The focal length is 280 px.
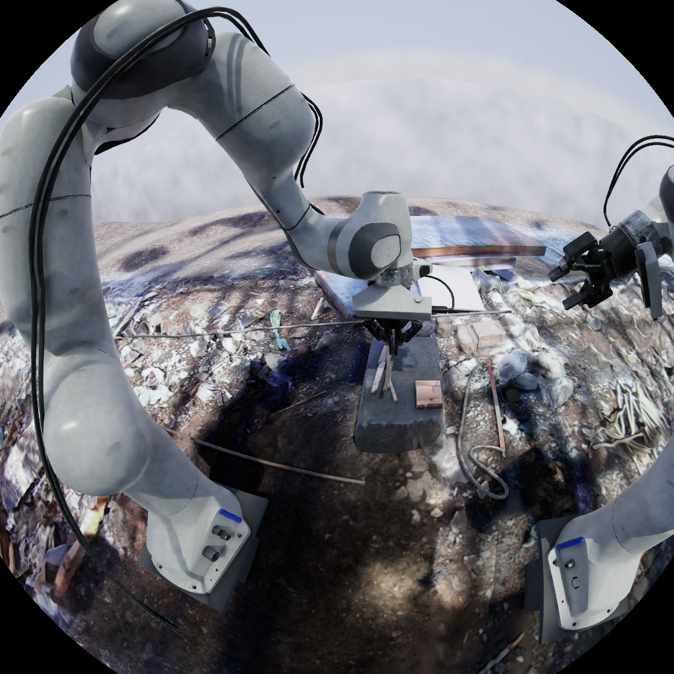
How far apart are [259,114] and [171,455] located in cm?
39.0

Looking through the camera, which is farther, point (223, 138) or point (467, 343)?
point (467, 343)

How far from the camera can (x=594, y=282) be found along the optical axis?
316 mm

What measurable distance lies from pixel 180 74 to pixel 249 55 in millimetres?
85

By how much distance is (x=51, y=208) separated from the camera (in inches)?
4.33

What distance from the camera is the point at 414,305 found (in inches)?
17.49

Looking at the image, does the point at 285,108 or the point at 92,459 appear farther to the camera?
the point at 285,108

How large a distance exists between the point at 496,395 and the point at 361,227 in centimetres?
58.9

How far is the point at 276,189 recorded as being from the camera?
1.141 ft

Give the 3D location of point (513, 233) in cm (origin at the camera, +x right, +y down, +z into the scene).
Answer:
(106.5, -62.5, 135.3)

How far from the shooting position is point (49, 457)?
0.364ft

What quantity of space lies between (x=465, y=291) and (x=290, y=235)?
851mm

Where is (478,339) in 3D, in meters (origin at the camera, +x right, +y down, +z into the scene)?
(0.455, 0.007, 0.810)

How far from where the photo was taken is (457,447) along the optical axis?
57.7 cm

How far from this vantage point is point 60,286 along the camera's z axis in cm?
13.7

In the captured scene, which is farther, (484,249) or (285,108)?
(484,249)

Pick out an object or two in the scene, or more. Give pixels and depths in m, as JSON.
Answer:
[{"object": "long thin rod", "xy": [306, 326], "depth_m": 0.922}, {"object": "large flat rectangular slab", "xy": [440, 232], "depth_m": 1.320}]

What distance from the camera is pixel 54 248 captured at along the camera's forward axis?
12.3 cm
